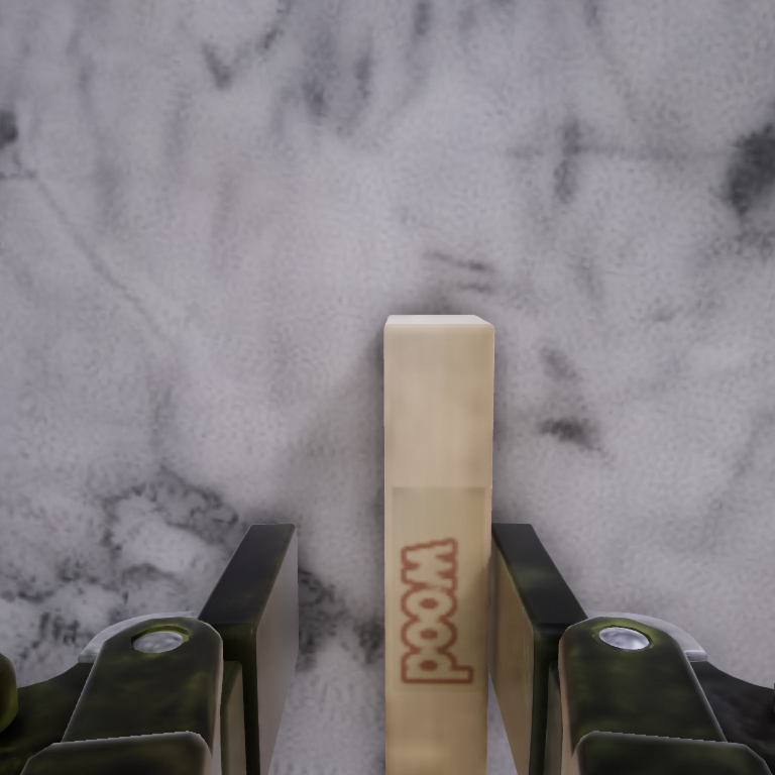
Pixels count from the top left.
> How far are the fingers' ends from the spot at pixel (x=438, y=278)? Tell me briefly.
Roughly 50 mm.
> If the end effector should aim straight at the spot at pixel (x=145, y=156), what in-plane move is needed? Answer in a sentence.
You'd go 40 mm left and 67 mm up.
> The spot at pixel (x=535, y=86): how far above or below the gripper axis, as the wrist camera sees it? Tell me briefly.
Approximately 78 mm up.
> To center the gripper on the spot at pixel (x=535, y=86), go left or right? Tell me briefly.
Easy: right.
